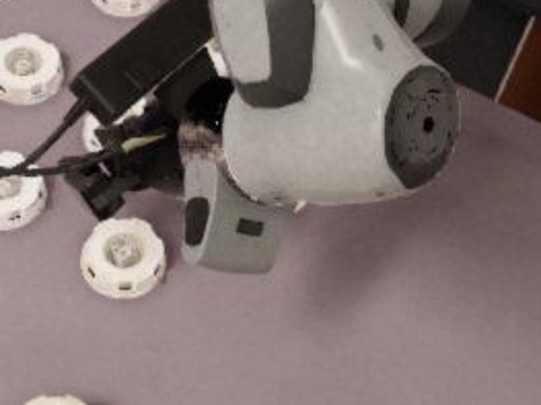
So how far away from us is the spot at column 38, row 56 in this picture in cm? 102.6 centimetres.
Which is closer to where the photo was taken from, the spot at column 426, row 282 or the spot at column 262, row 72? The spot at column 262, row 72.
I'm trying to tell which is farther from the camera, the spot at column 424, row 299 or the spot at column 229, row 66. The spot at column 424, row 299.
The spot at column 128, row 144 closer than 200 centimetres to the lens? Yes.
Depth of the spot at column 480, row 214 from the viewer in cm? 100.8 centimetres.
